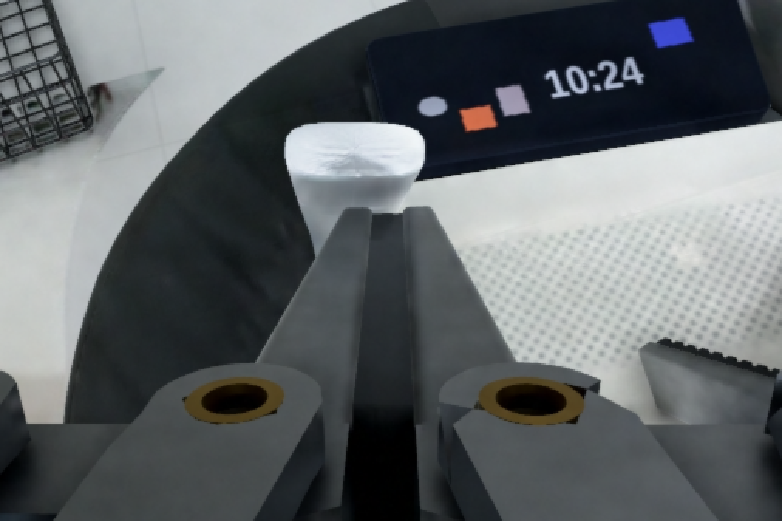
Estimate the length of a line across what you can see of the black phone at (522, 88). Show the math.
Real span ≈ 14.8 cm
Opposite edges: (377, 112), (753, 50)
Apparent span = √((753 - 377)² + (112 - 50)²) = 381 px
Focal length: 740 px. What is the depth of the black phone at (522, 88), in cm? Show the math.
Distance from the camera = focal length × real span / apparent span = 740 × 14.8 / 381 = 28.7 cm
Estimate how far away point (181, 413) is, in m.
0.043
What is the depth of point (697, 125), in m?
0.276
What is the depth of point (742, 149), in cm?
24.6
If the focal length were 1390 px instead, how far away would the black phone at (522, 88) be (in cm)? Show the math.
Distance from the camera = focal length × real span / apparent span = 1390 × 14.8 / 381 = 54.0 cm
